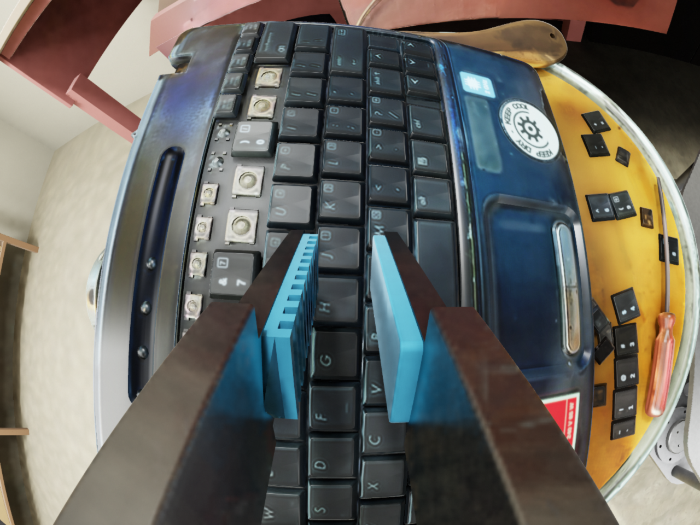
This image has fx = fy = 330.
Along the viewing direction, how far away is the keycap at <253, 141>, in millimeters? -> 123
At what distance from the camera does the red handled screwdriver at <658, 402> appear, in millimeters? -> 111
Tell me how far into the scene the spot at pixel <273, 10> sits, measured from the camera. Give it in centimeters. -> 95.1
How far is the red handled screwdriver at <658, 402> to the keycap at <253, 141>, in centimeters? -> 24.4
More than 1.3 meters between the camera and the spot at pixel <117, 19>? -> No
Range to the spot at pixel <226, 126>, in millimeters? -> 129
